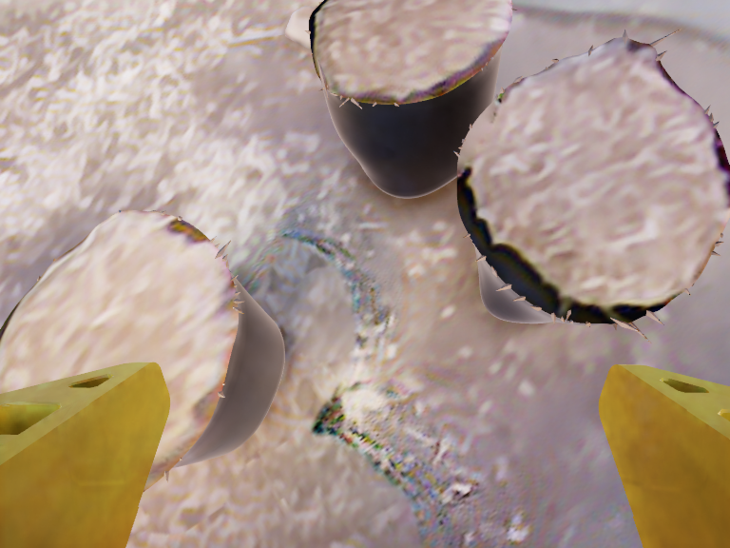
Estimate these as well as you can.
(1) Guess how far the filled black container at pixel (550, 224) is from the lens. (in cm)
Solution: 16.3
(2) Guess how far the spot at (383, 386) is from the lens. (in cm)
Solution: 26.2
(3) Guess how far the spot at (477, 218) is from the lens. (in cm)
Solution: 17.1
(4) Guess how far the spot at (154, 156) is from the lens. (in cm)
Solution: 30.9
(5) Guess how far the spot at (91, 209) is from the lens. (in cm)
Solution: 30.0
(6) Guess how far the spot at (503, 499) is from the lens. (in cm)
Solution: 24.4
